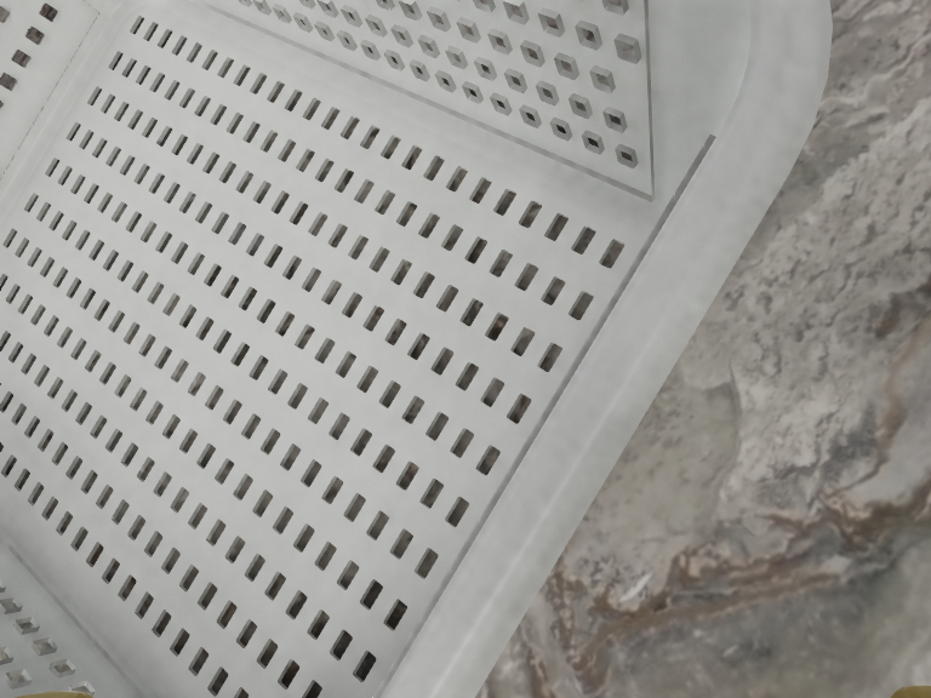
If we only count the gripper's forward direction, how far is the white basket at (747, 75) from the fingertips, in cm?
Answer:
7.8 centimetres forward.
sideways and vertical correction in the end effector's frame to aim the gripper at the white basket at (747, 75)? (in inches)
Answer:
You'd move 1.5 inches right and 1.9 inches up.
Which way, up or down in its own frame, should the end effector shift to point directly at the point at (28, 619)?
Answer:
In the tool frame, pointing straight at the point at (28, 619) requires the gripper to move down.
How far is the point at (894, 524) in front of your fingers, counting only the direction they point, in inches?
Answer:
The point at (894, 524) is 4.4 inches ahead.
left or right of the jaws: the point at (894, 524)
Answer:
I'm going with right.
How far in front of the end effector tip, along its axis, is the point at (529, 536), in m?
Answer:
About 0.046 metres along the axis.
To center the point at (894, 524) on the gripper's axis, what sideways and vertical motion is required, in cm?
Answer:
The gripper should go 9.3 centimetres right and 5.4 centimetres down.
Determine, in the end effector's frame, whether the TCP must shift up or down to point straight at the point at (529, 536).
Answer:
It's down in the gripper's frame.
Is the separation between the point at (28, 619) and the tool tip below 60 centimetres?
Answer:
Yes.
